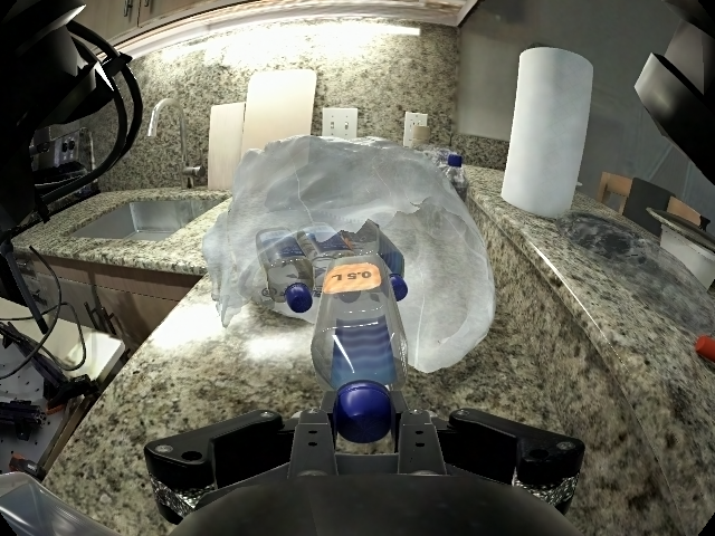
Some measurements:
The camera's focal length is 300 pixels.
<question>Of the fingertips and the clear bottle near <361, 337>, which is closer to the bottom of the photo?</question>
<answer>the fingertips</answer>
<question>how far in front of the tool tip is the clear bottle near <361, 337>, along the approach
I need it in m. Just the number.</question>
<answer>0.009</answer>
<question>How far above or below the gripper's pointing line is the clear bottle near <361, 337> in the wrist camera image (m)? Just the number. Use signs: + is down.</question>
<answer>-0.040</answer>
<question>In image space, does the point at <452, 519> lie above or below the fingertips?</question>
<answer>below</answer>
